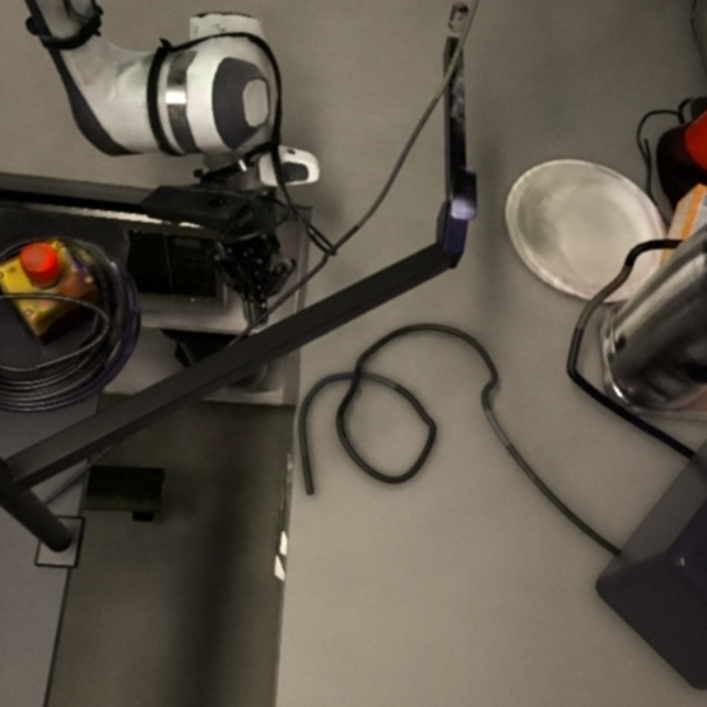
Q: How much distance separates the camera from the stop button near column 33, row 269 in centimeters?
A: 82 centimeters
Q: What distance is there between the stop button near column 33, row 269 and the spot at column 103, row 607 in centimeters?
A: 107 centimeters
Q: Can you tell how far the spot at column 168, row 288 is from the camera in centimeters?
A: 137 centimeters
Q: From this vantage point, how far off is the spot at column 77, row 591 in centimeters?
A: 169 centimeters
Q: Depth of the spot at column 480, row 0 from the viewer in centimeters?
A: 126 centimeters
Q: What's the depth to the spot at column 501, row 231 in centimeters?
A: 108 centimeters
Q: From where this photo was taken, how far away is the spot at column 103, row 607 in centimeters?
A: 168 centimeters
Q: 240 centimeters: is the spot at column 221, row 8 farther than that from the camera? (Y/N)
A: N
